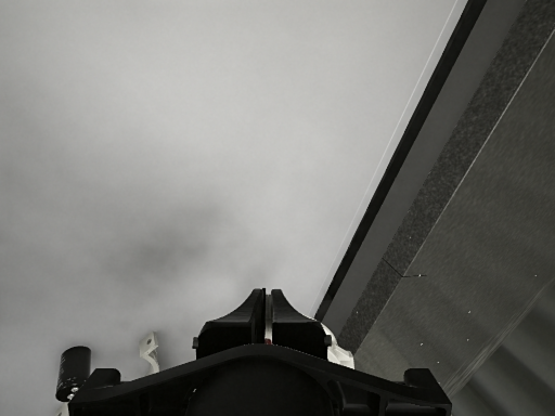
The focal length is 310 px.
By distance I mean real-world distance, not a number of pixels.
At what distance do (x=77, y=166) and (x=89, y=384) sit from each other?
17.4 centimetres

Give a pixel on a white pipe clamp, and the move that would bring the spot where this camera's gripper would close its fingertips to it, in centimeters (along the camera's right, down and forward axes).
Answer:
(150, 348), offset (-13.5, 9.2, 13.9)

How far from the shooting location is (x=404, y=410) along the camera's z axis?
12.2cm

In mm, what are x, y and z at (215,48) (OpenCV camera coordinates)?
(-48, -123, 239)

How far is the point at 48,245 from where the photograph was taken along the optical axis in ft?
0.86

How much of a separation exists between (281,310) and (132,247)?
0.19 meters

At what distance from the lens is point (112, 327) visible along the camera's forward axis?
1.101ft

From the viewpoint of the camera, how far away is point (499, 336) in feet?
2.13

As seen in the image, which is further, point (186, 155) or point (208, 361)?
point (186, 155)

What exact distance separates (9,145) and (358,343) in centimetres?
40.4

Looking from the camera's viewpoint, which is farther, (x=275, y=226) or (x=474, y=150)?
(x=275, y=226)

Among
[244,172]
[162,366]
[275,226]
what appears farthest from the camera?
[162,366]

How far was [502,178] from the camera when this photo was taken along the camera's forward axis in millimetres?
330

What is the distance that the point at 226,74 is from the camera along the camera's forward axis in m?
0.25

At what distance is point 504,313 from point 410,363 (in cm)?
22.9

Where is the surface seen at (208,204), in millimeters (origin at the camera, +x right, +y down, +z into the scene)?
(-68, -4, 307)

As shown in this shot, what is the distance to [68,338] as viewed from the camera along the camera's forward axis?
1.048 ft

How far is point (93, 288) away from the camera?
0.991 feet
